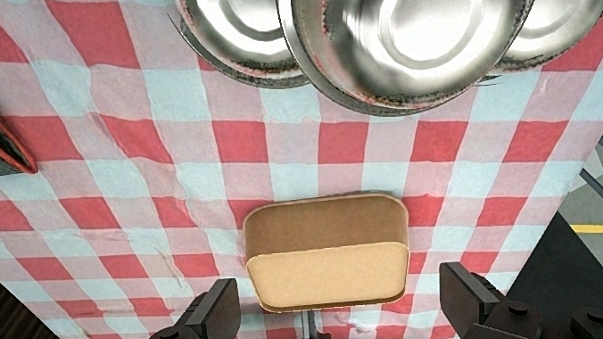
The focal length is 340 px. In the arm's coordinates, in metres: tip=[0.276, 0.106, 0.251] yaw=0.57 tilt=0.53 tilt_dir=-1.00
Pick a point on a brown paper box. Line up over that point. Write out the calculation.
Brown paper box: pixel (351, 270)
Where the gripper would land: (325, 118)
Gap right in the picture ≈ 0.014 m
Gap up in the picture ≈ -0.132 m
Picture right, in the arm's axes = (cos(yaw), sin(yaw)) = (cos(0.57), sin(0.57)) = (0.842, 0.540)
Picture up, in the arm's axes = (-sin(yaw), cos(yaw)) = (-0.540, 0.842)
Move = gap right × picture right + gap up × picture up = 0.014 × (0.842, 0.540) + (-0.132) × (-0.540, 0.842) = (0.083, -0.104) m
Goal = tip + move = (0.276, 0.106) + (0.083, -0.104) = (0.359, 0.002) m
Distance to move = √(0.083² + (-0.104)²) = 0.133 m
Lined up already (within 0.02 m)? 0.133 ≥ 0.02, so no
